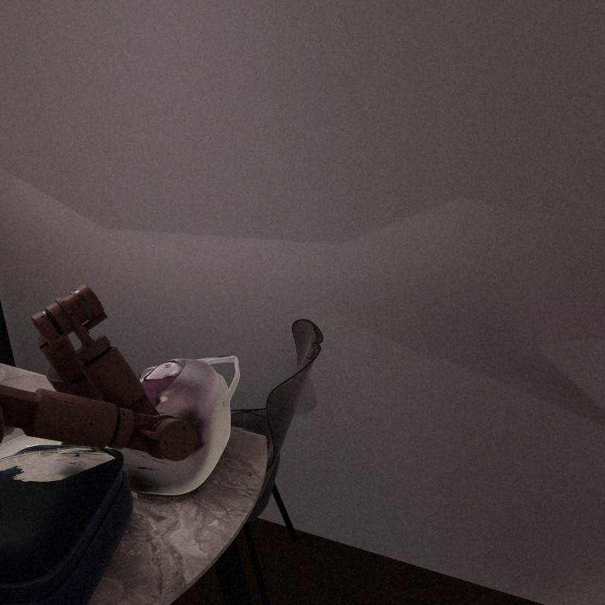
The spot at pixel (9,407) and the spot at pixel (75,584): which is further from the camera?
spot at pixel (75,584)
The spot at pixel (13,585) and the spot at pixel (6,488): which is further from the camera?
spot at pixel (6,488)
The spot at pixel (102,429) and the spot at pixel (211,400): which is further from the camera?
spot at pixel (211,400)
Estimate the true distance between the spot at pixel (211,400) and the spot at pixel (102,429). [centimetres] Leave out the unit.
54
